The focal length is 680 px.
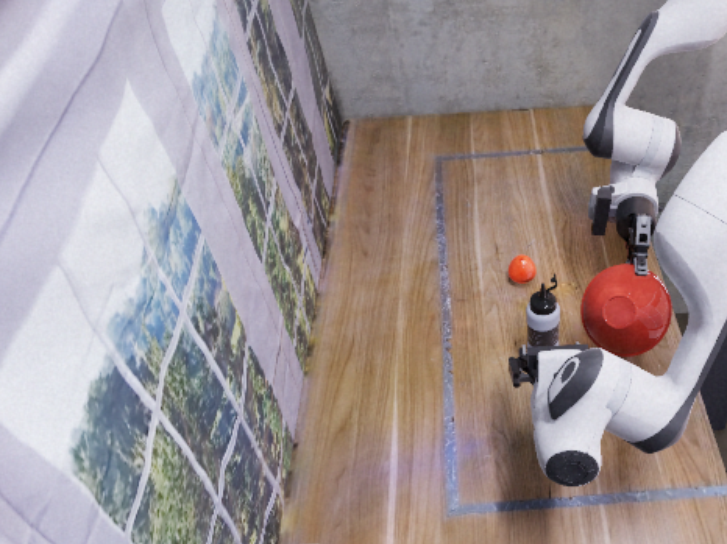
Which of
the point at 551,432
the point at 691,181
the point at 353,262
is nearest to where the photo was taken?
the point at 691,181

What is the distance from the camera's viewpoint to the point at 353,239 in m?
1.65

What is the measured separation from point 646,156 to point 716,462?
568 mm

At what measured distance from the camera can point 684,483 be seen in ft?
3.30

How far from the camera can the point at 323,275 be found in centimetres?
156.8

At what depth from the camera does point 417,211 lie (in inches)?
66.42

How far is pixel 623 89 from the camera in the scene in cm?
117.2

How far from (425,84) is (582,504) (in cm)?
130.4

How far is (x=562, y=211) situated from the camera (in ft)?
5.24

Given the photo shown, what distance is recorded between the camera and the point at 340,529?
1089 mm

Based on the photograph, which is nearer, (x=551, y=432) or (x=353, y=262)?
(x=551, y=432)

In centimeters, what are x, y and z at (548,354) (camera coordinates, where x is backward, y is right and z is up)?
(-92.6, 26.0, -11.6)

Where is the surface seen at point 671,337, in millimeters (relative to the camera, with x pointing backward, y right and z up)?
(-1243, 604, -125)

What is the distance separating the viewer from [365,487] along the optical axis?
1.14 metres

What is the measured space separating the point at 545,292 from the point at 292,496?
1.794ft

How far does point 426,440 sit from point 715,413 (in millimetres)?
1252
